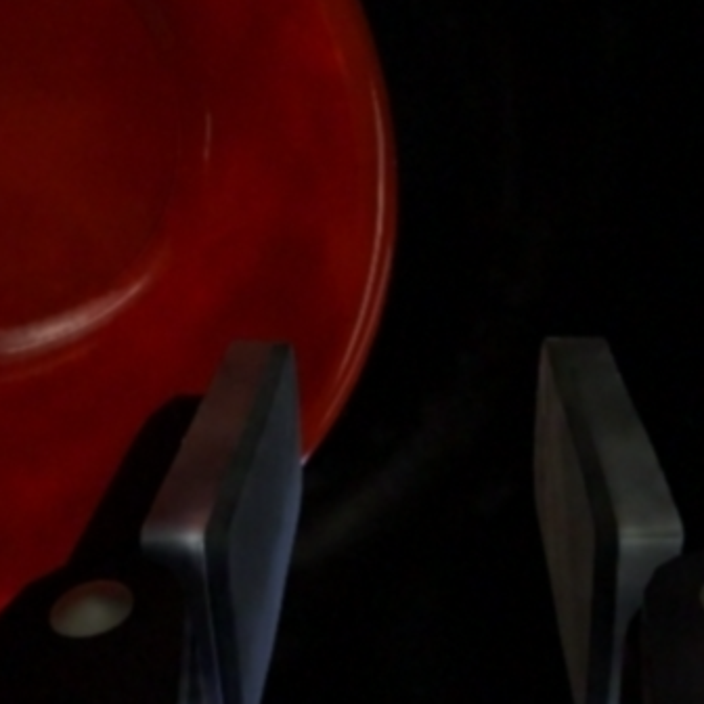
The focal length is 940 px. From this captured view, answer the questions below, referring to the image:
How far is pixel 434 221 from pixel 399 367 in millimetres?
38

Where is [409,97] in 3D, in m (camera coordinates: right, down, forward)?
(0.013, -0.054, 0.197)

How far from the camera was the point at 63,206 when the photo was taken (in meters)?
0.196

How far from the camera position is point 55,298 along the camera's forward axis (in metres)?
0.207

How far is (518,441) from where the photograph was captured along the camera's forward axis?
213 mm

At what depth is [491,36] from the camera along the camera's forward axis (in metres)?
0.189

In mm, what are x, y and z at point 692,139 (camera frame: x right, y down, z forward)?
(57, -35, 150)

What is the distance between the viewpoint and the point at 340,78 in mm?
141

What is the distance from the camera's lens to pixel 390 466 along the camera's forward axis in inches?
9.17

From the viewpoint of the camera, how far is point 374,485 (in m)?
0.234

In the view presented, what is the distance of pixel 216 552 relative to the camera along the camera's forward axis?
0.071 meters

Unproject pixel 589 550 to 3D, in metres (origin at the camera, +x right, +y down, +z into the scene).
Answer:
(0.019, 0.015, 0.072)

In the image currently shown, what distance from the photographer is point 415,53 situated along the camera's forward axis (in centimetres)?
19.3
